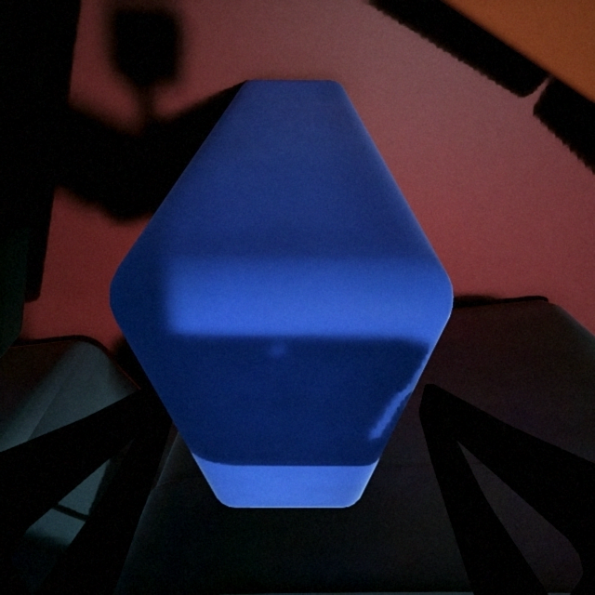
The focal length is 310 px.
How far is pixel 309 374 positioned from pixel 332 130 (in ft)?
0.335

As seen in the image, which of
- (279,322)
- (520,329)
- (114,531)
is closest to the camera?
(279,322)

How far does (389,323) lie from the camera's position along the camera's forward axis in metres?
0.061

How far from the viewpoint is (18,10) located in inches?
5.08

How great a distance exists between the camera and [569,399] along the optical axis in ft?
0.845

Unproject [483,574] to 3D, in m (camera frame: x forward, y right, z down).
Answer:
(0.077, 0.046, 0.068)

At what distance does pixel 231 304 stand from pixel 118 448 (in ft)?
0.173

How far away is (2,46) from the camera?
131 millimetres

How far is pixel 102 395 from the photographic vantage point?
40.0cm

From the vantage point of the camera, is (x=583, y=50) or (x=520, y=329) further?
(x=520, y=329)

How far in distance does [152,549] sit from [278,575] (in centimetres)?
9.0

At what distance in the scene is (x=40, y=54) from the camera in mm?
153

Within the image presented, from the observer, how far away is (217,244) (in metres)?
0.066

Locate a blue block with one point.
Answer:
(285, 363)

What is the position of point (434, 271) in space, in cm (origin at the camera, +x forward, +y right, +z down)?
(6.3, 2.7, -0.5)

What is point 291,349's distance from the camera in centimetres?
6.6

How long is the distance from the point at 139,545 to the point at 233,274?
0.261 meters
